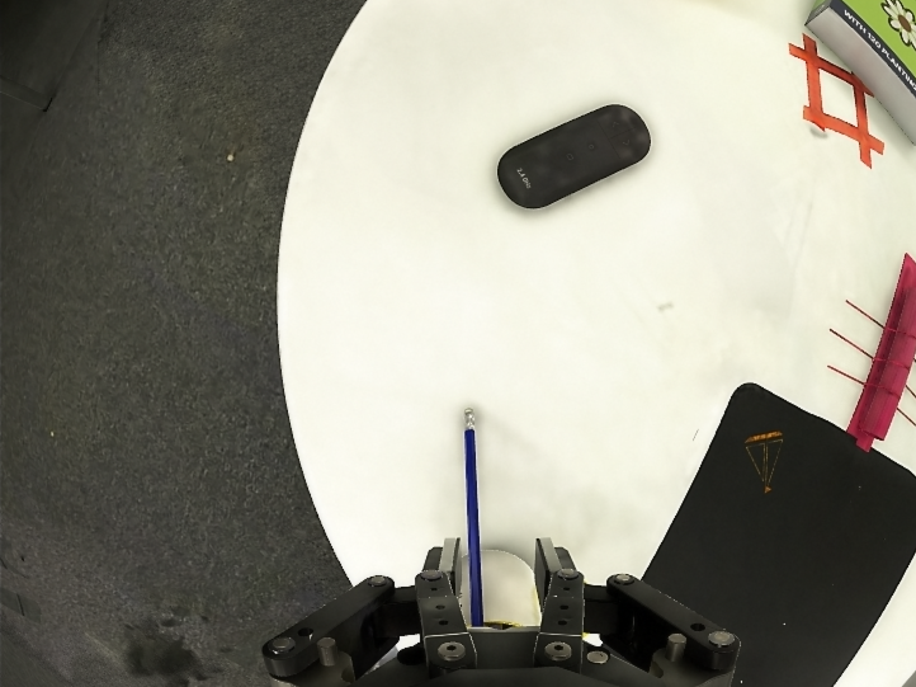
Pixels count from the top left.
Along the tool's pointing axis, how far past the tip is the blue pencil at (471,509) in cm? Roughly is fine.
9
relative position of the pink holder at (897,371) wrt fingertips in gripper coords
I need it in cm. Roughly is fine. Positive means right and down and forward.
[37, -8, 13]
sideways offset the spot at pixel (830,473) vs gripper
I need it in cm. Roughly is fine. Count right as positive.
32
How far is the black rounded slab at (565,149) in front of your fingers, counting only the direction they point in cm? Roughly is fine.
12
Please say whether the black rounded slab at (565,149) lies to the right of the robot's hand. Return a boolean.
True
Would the tool's pointing direction hit within 4.8 cm of the spot at pixel (358,511)? Return a boolean.
False
